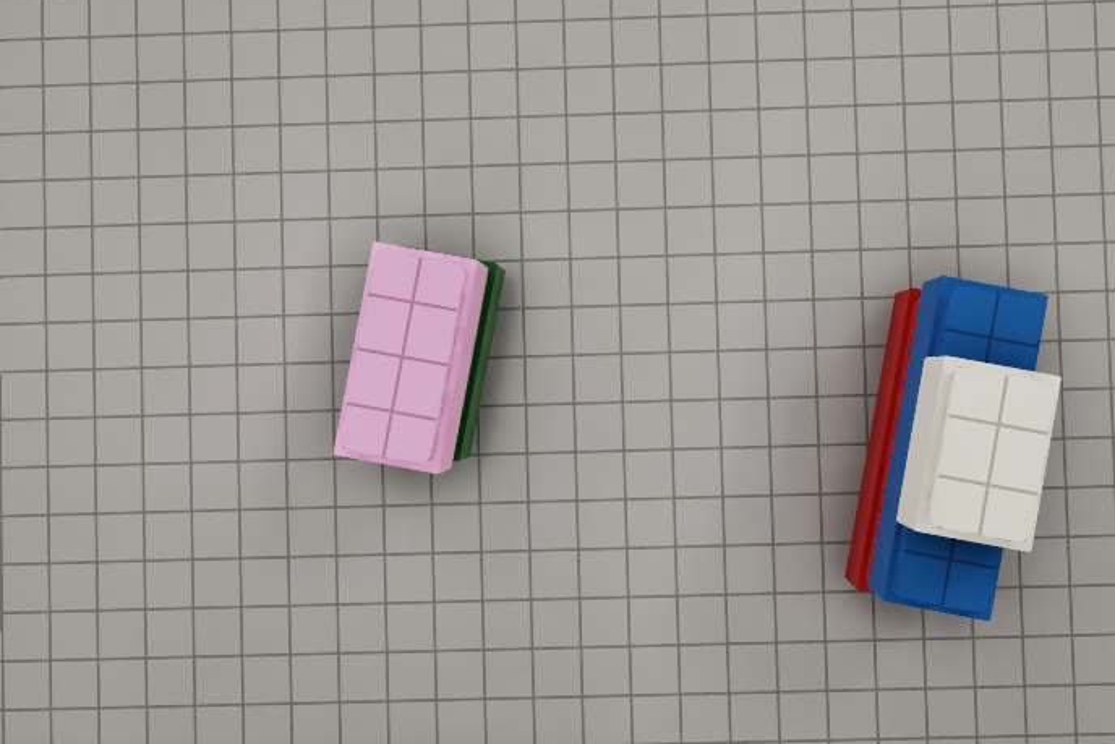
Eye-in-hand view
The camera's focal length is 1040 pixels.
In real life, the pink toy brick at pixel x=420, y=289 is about 0.031 m long.
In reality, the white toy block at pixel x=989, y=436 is 0.018 m wide.
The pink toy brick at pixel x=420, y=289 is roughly 0.018 m across.
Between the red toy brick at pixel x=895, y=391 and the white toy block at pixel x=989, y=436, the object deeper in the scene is the red toy brick.
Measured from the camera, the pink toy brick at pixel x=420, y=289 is 0.150 m away.
